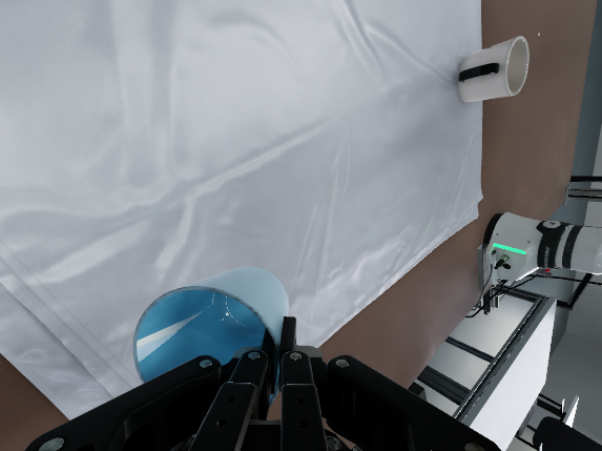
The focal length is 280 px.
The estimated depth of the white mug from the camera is 0.52 meters.
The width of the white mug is 0.09 meters.
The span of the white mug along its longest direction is 0.14 meters.
